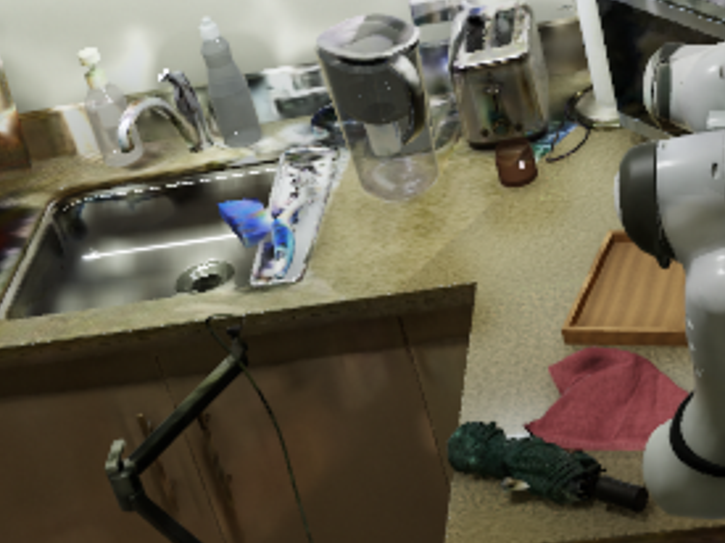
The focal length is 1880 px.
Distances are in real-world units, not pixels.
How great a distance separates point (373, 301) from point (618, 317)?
1.337 ft

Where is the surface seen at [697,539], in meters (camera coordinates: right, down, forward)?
(0.399, 0.319, 2.250)

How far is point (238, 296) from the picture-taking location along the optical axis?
294.3 centimetres

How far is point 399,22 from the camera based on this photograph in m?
3.005

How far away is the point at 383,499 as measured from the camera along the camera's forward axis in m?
3.104

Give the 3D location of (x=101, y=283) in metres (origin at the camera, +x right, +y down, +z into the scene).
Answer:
(-0.473, 0.022, 3.404)

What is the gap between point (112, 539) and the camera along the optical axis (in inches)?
127.04

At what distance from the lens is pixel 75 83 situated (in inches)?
136.15

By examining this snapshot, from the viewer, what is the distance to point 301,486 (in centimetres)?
311.0

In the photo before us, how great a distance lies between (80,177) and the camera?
3.431 m

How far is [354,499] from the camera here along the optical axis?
10.208 ft

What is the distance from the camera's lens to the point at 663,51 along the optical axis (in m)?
2.128

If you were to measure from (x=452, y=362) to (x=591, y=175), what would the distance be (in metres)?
0.374

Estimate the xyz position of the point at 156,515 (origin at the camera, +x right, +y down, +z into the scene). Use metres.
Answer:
(-0.229, 0.271, 2.088)
